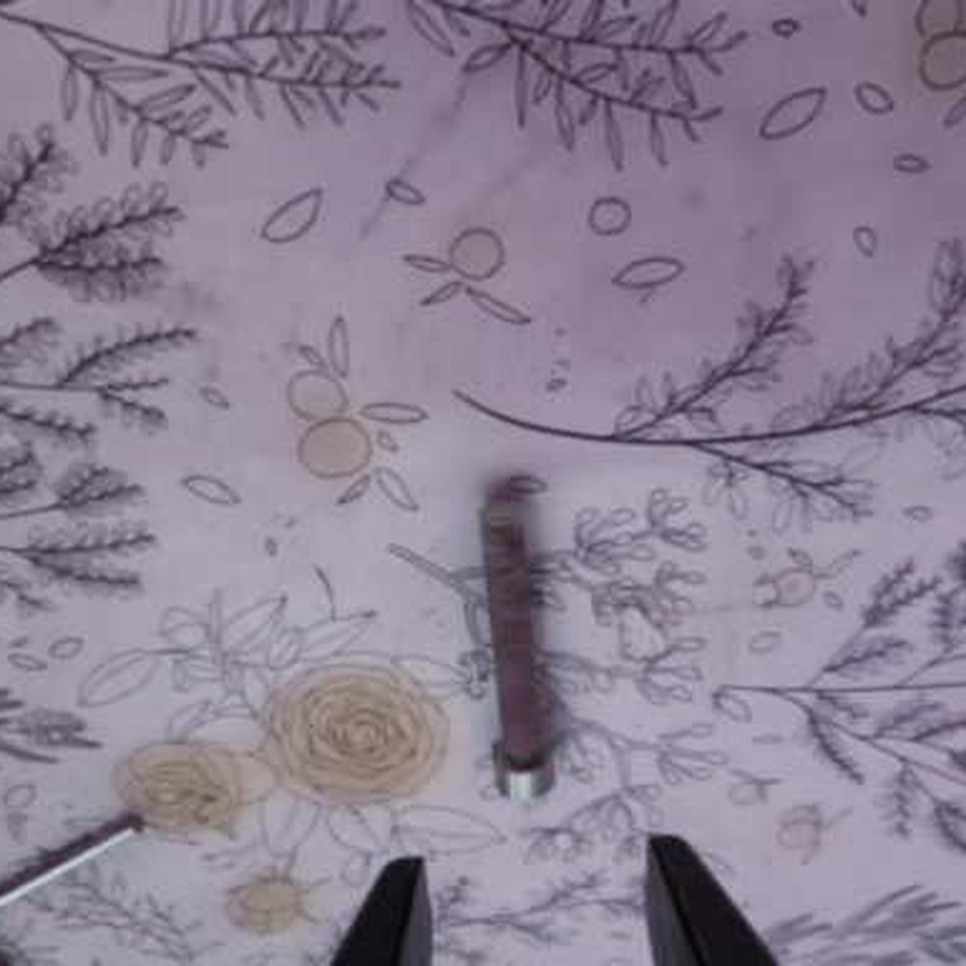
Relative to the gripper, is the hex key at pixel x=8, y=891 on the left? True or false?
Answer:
true
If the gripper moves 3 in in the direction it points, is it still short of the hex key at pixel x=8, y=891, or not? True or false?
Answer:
false
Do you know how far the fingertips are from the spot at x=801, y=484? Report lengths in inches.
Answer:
around 3.3 in
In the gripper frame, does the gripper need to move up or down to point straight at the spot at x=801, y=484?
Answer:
up
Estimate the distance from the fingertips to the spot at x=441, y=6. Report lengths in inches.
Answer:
around 4.8 in
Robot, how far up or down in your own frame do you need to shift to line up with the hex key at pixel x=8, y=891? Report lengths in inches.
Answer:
2.4 in down
